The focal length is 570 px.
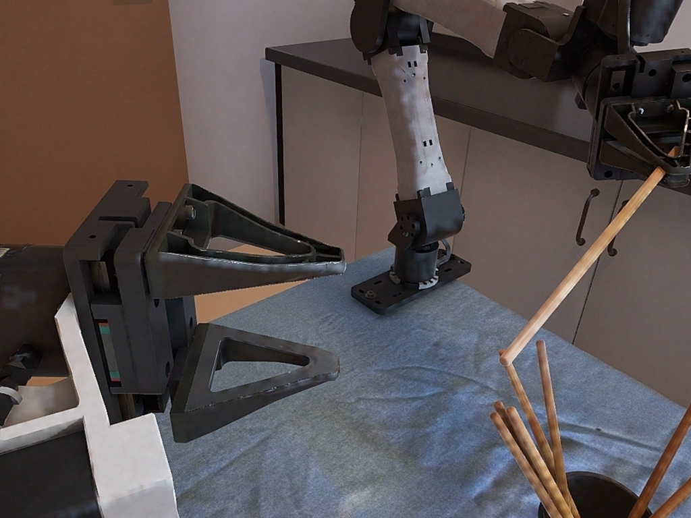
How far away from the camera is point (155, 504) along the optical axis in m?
0.164

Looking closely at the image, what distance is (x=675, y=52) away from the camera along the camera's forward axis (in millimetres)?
416

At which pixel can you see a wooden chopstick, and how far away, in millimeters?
(650, 183), 373 millimeters

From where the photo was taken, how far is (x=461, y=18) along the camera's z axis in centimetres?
61.2

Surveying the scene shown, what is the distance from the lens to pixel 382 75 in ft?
2.448

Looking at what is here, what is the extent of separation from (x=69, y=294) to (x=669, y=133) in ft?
1.414

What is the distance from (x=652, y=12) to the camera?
1.495 feet

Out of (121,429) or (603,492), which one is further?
(603,492)

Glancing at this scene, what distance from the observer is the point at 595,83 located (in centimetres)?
47.7

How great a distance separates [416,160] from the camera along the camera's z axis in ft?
2.442

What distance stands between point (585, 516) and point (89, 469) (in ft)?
1.429

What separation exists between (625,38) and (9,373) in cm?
49.3

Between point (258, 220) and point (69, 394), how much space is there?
100 mm

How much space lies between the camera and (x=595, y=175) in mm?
464

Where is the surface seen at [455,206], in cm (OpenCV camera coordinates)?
(15.0, -7.1, 76.9)

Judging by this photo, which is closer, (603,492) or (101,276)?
(101,276)

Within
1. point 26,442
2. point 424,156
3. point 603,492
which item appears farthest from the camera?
point 424,156

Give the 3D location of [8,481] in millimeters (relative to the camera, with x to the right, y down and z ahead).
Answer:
(-94, 62, 157)
